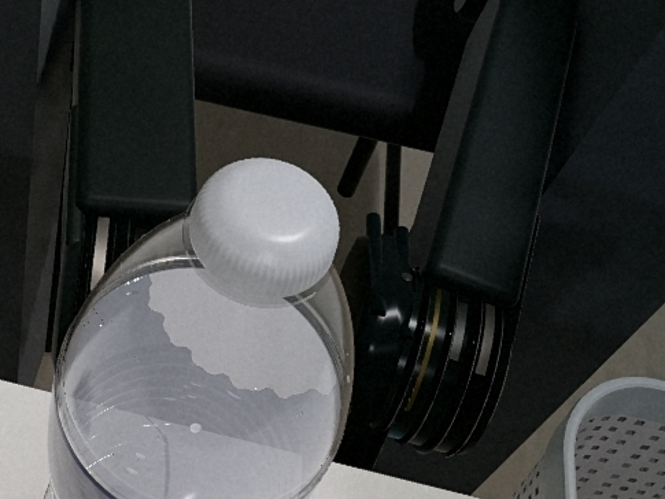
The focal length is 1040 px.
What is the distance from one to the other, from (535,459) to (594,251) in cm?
65.2

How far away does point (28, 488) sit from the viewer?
34.6 centimetres

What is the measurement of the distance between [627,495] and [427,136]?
1.932ft

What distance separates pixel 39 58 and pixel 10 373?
456 millimetres

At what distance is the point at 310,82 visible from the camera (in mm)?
859

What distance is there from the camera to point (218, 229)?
0.174 meters

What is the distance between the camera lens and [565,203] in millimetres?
744

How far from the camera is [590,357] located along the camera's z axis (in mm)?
897

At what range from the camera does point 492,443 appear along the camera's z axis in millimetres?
1041

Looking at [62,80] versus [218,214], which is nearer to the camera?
[218,214]

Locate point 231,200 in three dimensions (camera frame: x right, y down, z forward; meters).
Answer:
(-0.017, -0.008, 0.175)

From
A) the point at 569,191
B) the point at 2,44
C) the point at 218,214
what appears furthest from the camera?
the point at 569,191

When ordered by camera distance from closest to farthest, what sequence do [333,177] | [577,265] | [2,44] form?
[2,44], [577,265], [333,177]

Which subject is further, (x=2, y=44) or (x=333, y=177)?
(x=333, y=177)

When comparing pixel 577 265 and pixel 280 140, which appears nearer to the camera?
pixel 577 265

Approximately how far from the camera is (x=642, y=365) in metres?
1.510

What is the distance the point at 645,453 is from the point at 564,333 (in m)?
0.576

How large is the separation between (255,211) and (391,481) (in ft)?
0.759

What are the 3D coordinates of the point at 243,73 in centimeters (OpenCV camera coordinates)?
(-7.3, -14.4, 84.9)

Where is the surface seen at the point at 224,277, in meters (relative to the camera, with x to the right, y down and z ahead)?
(-0.018, 0.005, 0.176)

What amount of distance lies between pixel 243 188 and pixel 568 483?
0.128 m

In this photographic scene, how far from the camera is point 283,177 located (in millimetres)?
181

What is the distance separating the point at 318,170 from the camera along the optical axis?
155.2 cm
